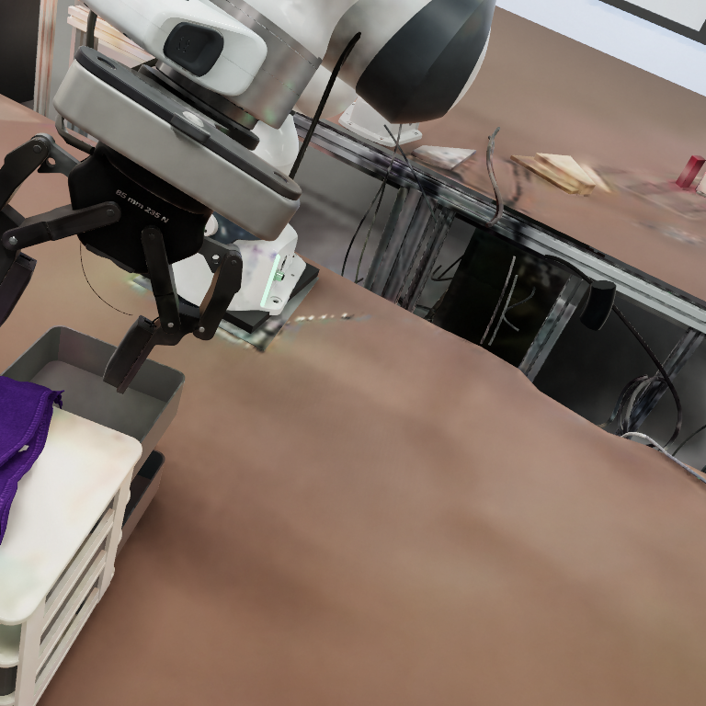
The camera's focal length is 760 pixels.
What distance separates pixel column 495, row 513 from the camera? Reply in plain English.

From the viewpoint of this photo, pixel column 495, row 513 is 85.6 cm away.

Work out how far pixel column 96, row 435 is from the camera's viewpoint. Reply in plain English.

As far as I can tell, pixel column 96, row 435 is 55.8 cm from the camera.

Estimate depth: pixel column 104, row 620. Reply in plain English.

Pixel column 104, row 620 has a depth from the camera of 61.4 cm.

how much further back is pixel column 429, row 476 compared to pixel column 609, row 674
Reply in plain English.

The extra depth of pixel column 429, row 476 over pixel column 609, row 674 is 14.1 cm.

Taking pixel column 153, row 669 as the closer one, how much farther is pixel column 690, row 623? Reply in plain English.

The depth gap between pixel column 153, row 669 and the farther pixel column 690, row 623 is 22.1 cm.

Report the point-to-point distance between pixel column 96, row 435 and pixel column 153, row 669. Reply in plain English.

The distance separating pixel column 96, row 435 and pixel column 153, row 669 is roughly 19.4 cm.

